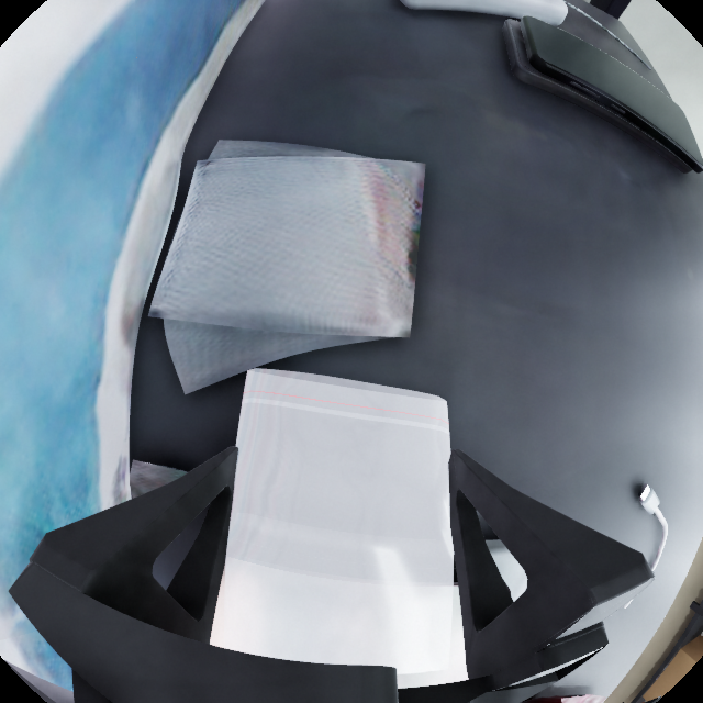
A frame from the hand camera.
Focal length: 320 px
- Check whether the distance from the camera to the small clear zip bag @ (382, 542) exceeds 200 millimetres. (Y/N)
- N
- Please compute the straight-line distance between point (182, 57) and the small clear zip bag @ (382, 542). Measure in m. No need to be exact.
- roughly 0.20 metres
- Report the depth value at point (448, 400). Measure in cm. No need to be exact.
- roughly 12 centimetres
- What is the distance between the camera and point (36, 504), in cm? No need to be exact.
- roughly 5 centimetres
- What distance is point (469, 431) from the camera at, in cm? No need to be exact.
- roughly 12 centimetres
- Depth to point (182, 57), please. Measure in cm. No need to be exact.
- roughly 8 centimetres
